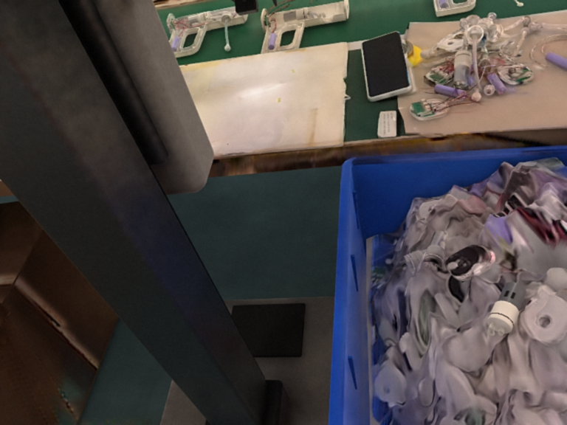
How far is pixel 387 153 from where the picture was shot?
0.776m

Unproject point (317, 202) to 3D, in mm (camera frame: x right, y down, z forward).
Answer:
(129, -37, 1780)

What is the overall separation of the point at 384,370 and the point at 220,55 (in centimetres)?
82.1

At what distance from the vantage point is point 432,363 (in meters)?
0.620

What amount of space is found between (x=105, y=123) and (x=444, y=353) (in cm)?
48.1

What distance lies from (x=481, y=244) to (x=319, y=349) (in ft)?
2.008

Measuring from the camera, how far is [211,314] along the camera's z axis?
0.735m

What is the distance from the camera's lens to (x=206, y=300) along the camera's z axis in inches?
28.31

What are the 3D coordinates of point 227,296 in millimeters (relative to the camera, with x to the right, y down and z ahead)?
(-187, 280, 1567)

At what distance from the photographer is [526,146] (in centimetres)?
73.8

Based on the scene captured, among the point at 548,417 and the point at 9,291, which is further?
the point at 9,291

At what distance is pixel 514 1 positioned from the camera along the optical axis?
3.392 ft

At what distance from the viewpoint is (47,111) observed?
16.16 inches

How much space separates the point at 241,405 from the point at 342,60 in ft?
2.266

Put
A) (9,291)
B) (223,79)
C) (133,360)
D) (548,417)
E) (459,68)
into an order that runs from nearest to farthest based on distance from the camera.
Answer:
(548,417) < (459,68) < (223,79) < (9,291) < (133,360)

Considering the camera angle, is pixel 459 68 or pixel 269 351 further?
pixel 269 351

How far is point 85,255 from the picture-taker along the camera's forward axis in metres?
0.560
